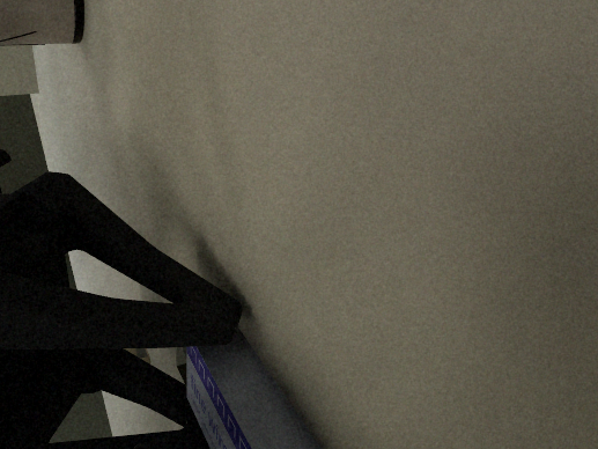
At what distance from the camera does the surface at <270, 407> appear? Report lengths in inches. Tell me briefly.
From where the picture was taken, the surface at <270, 407> is about 4.4 inches away.

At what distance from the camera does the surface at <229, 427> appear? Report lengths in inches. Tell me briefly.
From where the picture was taken, the surface at <229, 427> is about 4.4 inches away.

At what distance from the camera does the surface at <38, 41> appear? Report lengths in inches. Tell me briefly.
From where the picture was taken, the surface at <38, 41> is about 10.7 inches away.

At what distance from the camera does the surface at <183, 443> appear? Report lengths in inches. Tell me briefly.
From where the picture was taken, the surface at <183, 443> is about 5.4 inches away.

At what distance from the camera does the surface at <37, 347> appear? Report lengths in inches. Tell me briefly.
From where the picture was taken, the surface at <37, 347> is about 4.0 inches away.

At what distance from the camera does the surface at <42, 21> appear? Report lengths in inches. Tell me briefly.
From where the picture was taken, the surface at <42, 21> is about 10.1 inches away.

